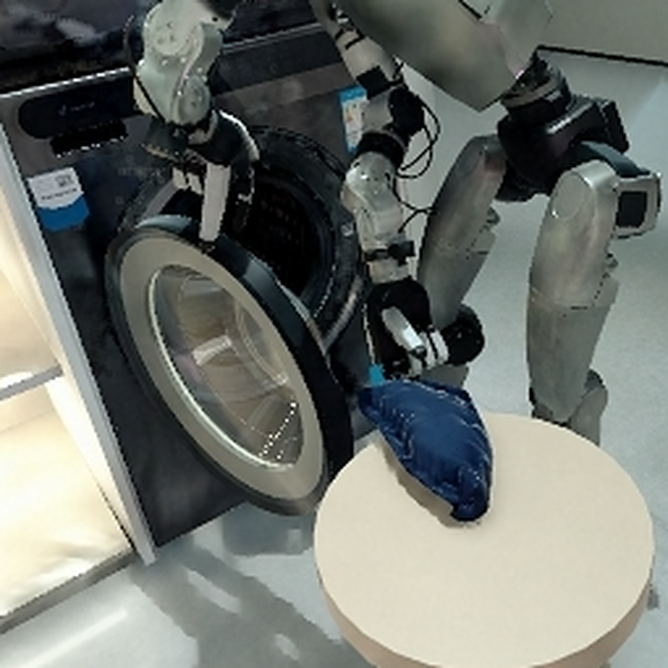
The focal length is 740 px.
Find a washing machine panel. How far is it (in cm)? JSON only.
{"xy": [64, 140], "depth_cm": 104.7}
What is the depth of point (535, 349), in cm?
96.1
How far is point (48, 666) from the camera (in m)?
1.177
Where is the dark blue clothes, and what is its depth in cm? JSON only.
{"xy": [407, 420], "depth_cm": 82.3}
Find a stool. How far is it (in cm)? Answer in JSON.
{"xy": [561, 530], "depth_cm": 72.8}
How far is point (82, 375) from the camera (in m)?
1.136
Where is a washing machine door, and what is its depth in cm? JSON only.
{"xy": [192, 365], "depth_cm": 98.6}
